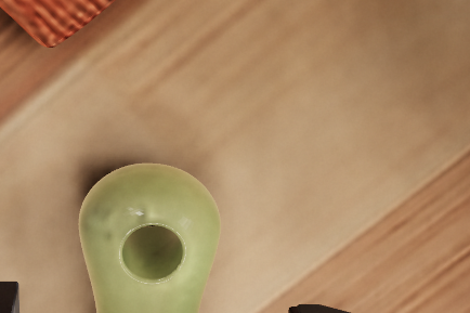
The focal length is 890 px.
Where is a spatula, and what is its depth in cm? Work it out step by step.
Position in the image: (154, 303)
Edges: (88, 273), (209, 270)
Size in pixels = sqrt((209 - 88)**2 + (273 - 270)**2) = 121 px
Physical size ~ 2.0 cm
Distance from the camera = focal length * physical size / size in pixels = 890 * 2.0 / 121 = 14.7 cm
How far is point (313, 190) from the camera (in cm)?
16.3
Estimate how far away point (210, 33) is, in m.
0.154
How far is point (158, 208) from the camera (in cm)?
14.3
